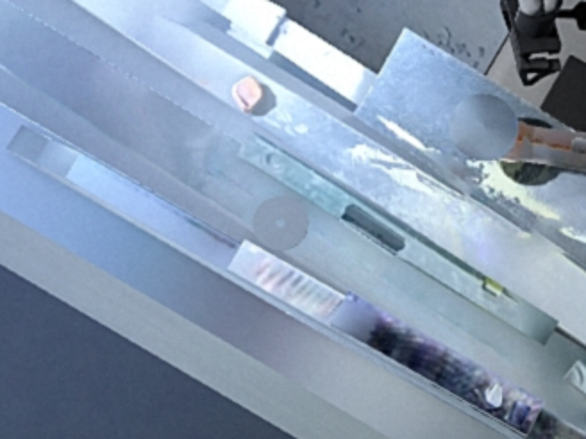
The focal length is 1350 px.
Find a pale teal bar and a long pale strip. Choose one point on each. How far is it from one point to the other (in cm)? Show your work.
Pale teal bar: at (486, 295), depth ≈ 229.3 cm
Long pale strip: at (352, 159), depth ≈ 235.1 cm
Gap in the image plane ≈ 32.5 cm
Depth gap = 235.1 - 229.3 = 5.8 cm
Straight-line distance = √(gap in the image plane² + depth gap²) = √(32.5² + 5.8²) = 33.0 cm
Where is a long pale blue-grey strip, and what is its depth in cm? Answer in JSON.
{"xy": [147, 206], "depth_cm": 194.1}
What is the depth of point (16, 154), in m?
1.986
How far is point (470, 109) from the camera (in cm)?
228.1
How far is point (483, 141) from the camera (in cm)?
227.1
